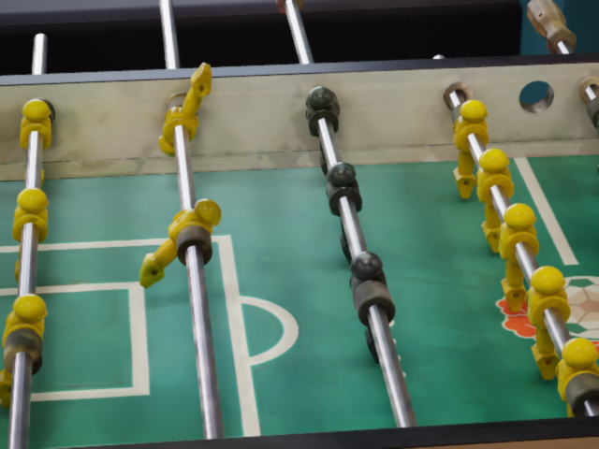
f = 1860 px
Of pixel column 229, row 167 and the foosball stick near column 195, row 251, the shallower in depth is the foosball stick near column 195, row 251.
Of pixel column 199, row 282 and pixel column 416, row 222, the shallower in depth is pixel column 199, row 282.
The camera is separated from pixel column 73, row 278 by 1.8 m.
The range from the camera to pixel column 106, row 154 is 2.0 m.
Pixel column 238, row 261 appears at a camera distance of 1.8 m.
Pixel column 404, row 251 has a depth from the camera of 1.9 m.
